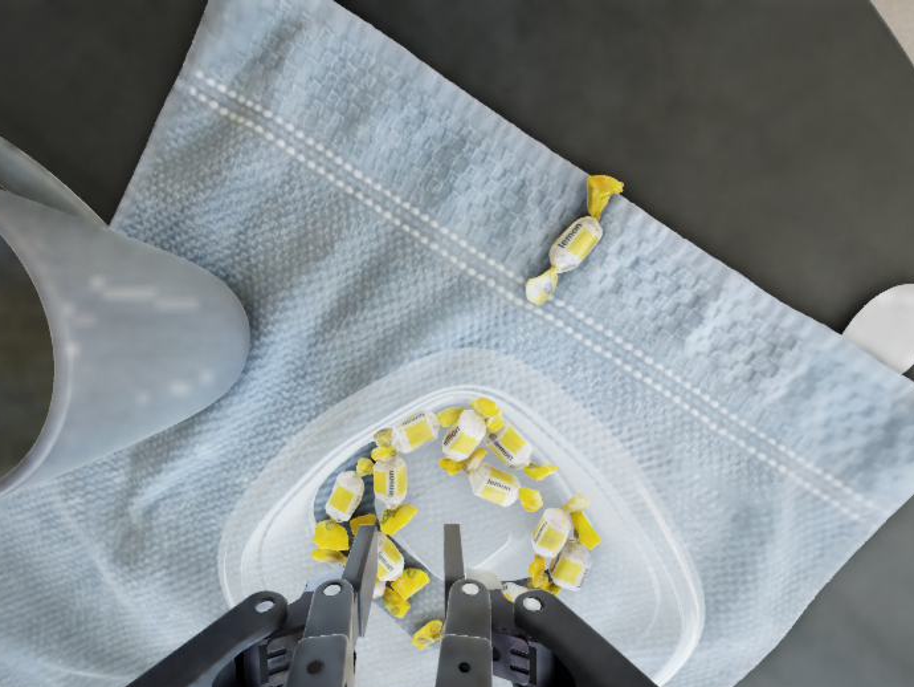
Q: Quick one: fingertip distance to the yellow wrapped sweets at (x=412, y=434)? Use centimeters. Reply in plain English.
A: The separation between the fingertips and the yellow wrapped sweets at (x=412, y=434) measures 4.8 cm.
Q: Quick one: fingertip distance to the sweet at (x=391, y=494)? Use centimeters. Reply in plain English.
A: The separation between the fingertips and the sweet at (x=391, y=494) measures 3.3 cm.
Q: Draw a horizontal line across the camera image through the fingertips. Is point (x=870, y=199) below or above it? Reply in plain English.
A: Point (x=870, y=199) appears above the fingertips in the camera image.
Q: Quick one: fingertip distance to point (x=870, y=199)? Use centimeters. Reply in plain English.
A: The separation between the fingertips and point (x=870, y=199) measures 26.1 cm.
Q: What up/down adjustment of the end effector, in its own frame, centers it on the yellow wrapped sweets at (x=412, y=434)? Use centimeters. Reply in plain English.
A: The up/down offset of the yellow wrapped sweets at (x=412, y=434) from the tool axis, in the tool frame, is 4.1 cm up.
